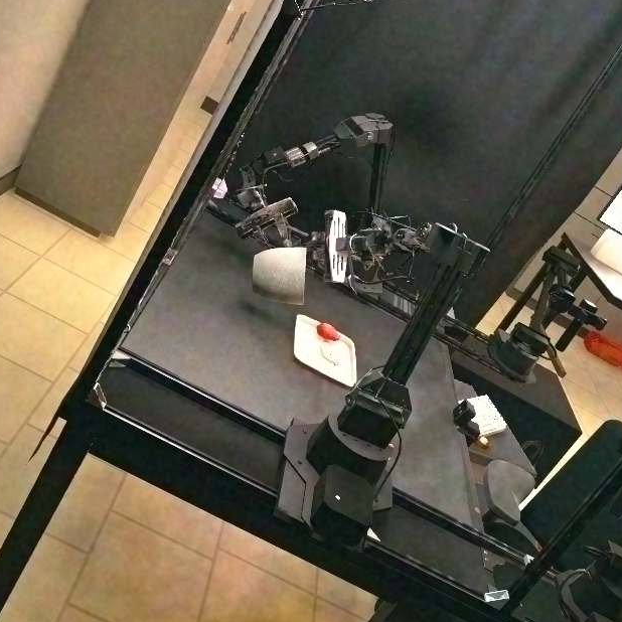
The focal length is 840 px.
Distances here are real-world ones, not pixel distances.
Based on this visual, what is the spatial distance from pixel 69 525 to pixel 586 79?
175.4 cm

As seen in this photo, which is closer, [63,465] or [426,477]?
[63,465]

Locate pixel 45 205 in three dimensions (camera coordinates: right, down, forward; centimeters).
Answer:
(-109.3, -43.4, 345.7)

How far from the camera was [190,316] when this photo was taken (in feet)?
5.459

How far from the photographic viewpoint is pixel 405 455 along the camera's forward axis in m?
1.648

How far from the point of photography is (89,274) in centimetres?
321.1

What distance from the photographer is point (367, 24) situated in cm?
215.0

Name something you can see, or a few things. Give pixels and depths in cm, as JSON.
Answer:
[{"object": "deep round container", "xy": [275, 280], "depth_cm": 174.4}]

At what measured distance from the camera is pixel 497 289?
8.101 ft

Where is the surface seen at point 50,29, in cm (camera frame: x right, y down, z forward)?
(-90.1, -97.4, 289.6)

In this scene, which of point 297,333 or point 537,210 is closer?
point 297,333

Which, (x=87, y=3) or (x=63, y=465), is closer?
(x=63, y=465)

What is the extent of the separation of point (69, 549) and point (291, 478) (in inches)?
37.79

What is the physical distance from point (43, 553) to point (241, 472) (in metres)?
0.938

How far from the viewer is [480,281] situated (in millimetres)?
2421

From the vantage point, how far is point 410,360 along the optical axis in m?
1.359

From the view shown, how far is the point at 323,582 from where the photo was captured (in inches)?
95.81

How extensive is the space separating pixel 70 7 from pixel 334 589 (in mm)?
2171
